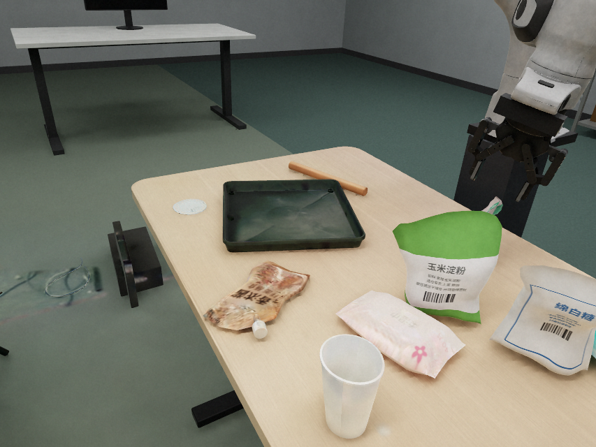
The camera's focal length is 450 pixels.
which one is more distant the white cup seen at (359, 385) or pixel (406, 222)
pixel (406, 222)
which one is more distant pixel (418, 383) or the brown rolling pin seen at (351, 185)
brown rolling pin seen at (351, 185)
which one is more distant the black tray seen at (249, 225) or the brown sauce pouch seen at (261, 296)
black tray
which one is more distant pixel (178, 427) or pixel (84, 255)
pixel (84, 255)
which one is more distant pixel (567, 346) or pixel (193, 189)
pixel (193, 189)
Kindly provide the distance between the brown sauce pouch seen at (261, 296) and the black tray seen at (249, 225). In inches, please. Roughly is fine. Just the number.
10
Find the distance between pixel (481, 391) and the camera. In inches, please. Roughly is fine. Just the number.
24
